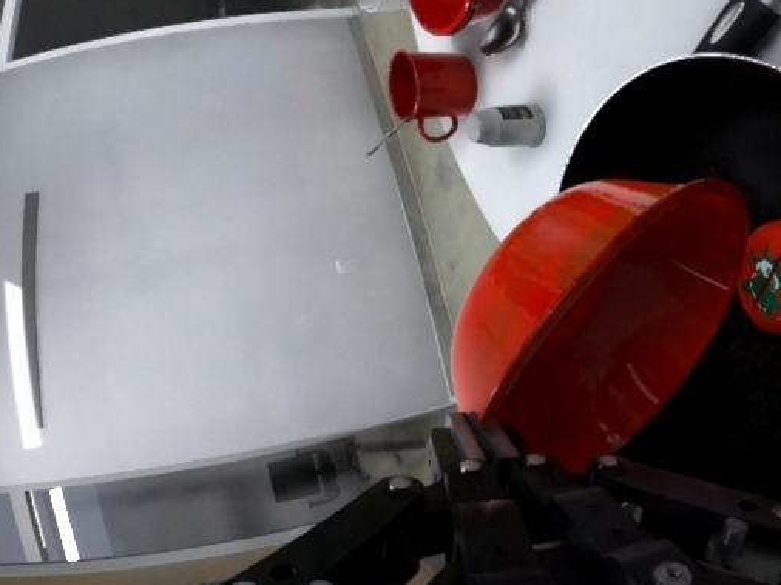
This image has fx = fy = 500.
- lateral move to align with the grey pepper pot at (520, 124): 119 mm right
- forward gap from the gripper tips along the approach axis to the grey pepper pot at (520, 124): 289 mm
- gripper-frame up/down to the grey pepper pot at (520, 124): 162 mm up
